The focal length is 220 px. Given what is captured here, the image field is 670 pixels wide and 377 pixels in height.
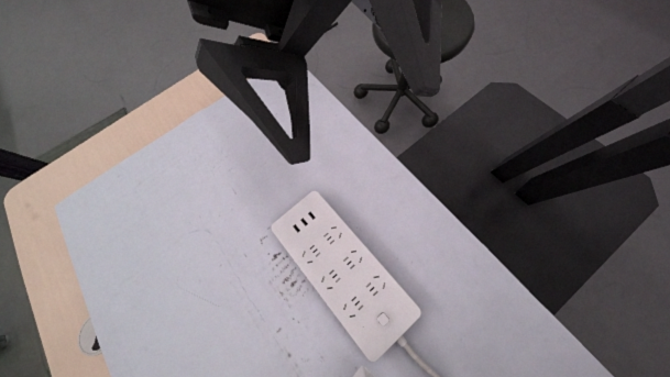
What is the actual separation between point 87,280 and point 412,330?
48.7cm

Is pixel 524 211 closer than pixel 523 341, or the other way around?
pixel 523 341

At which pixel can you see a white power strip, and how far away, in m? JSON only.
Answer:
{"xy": [383, 302], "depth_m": 0.280}

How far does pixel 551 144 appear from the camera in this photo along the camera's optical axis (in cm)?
51.9

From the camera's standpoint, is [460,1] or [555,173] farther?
[460,1]

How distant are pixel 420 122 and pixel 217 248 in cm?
103.0

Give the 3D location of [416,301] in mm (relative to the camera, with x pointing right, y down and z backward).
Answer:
(109, 153, -301)

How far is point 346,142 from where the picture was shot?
378 millimetres

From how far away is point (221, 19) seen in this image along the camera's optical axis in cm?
12.3

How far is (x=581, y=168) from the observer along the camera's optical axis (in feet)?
1.64

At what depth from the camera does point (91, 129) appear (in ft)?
3.89

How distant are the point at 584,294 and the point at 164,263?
1300 millimetres

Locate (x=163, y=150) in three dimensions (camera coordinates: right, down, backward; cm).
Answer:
(-31.2, -7.0, -39.7)

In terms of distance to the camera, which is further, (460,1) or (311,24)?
(460,1)

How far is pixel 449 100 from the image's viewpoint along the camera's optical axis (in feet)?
3.60

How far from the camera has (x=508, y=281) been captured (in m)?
0.30

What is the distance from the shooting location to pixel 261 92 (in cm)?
42.0

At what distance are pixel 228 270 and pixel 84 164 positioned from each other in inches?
14.73
